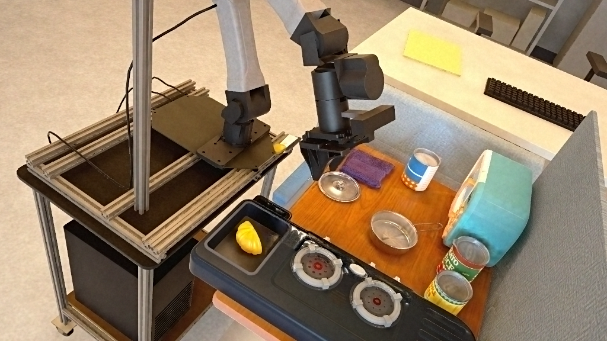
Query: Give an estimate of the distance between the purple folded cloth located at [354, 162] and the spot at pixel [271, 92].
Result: My estimate is 1.59 metres.
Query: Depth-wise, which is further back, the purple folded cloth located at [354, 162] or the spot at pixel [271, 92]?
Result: The spot at pixel [271, 92] sits farther back.
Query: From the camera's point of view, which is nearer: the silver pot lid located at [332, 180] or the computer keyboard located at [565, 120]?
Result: I'd say the silver pot lid.
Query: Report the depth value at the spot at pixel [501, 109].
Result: It's 1.41 metres away.
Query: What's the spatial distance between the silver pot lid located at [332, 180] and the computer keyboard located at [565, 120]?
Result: Around 0.91 metres.
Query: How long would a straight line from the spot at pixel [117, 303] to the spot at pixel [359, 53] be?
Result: roughly 1.04 metres
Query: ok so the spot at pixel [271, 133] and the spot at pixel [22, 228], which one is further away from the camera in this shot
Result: The farther one is the spot at pixel [22, 228].
